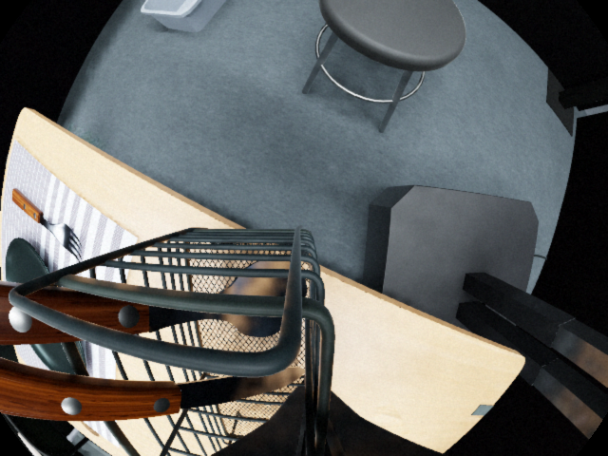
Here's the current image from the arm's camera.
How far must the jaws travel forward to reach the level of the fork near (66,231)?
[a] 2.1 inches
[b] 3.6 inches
[b]
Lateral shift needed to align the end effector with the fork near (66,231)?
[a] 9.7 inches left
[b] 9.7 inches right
[a]
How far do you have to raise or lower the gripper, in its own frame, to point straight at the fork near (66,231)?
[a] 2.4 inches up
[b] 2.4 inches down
[a]
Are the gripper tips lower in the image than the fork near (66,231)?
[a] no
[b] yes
[b]
